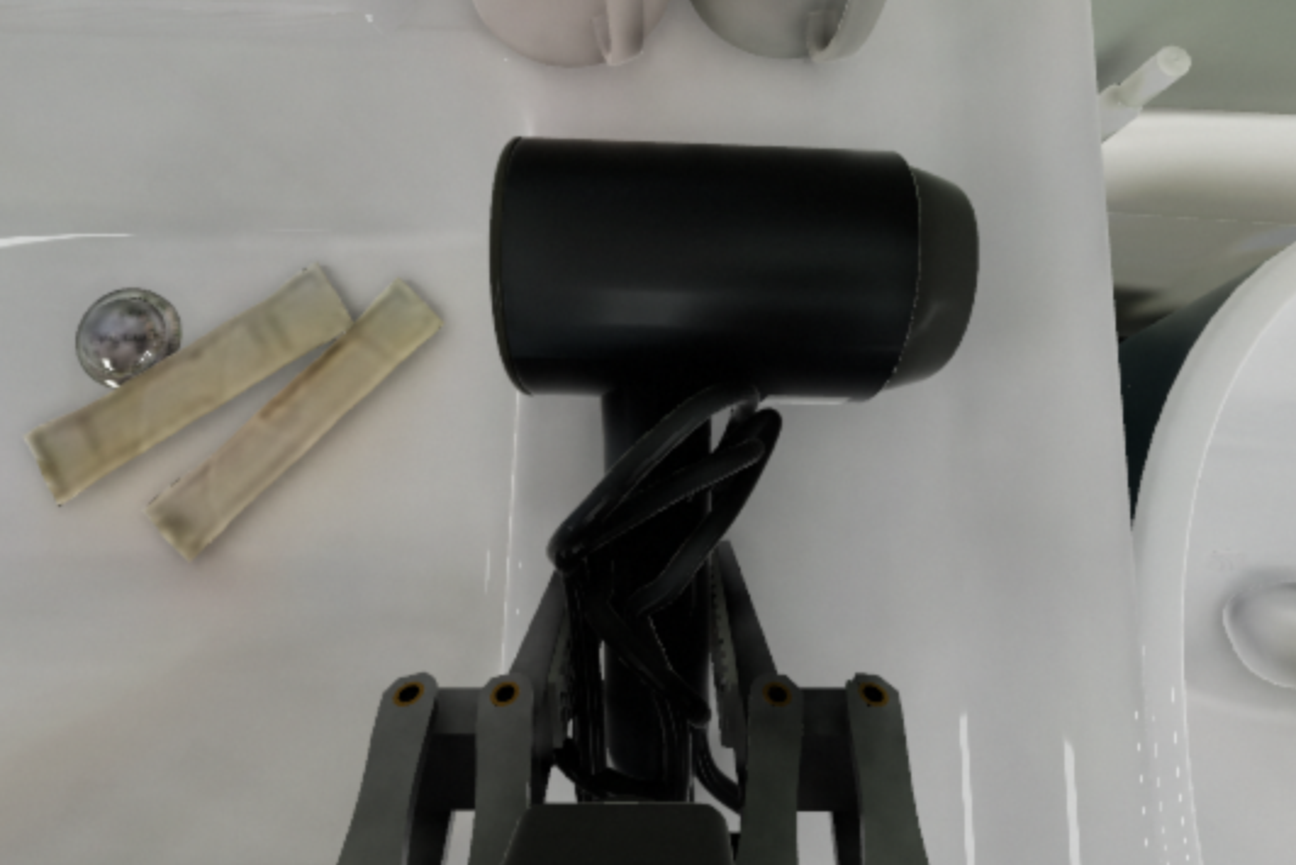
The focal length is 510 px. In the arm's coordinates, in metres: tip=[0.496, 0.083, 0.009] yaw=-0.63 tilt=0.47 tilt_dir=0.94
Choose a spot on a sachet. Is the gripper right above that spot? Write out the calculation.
Sachet: at (196, 525)
Spot straight below the gripper: (649, 570)
Gap right in the picture ≈ -0.280 m
Gap up in the picture ≈ 0.002 m
Picture right, in the arm's axes = (cos(yaw), sin(yaw)) = (cos(-0.63), sin(-0.63)) = (0.808, -0.589)
Picture up, in the arm's axes = (-sin(yaw), cos(yaw)) = (0.589, 0.808)
Move = gap right × picture right + gap up × picture up = -0.280 × (0.808, -0.589) + 0.002 × (0.589, 0.808) = (-0.225, 0.167) m
Goal = tip + move = (0.496, 0.083) + (-0.225, 0.167) = (0.271, 0.250) m
Length of the move = √((-0.225)² + 0.167²) = 0.280 m
Lined up (within 0.02 m)? 0.280 ≥ 0.02, so no
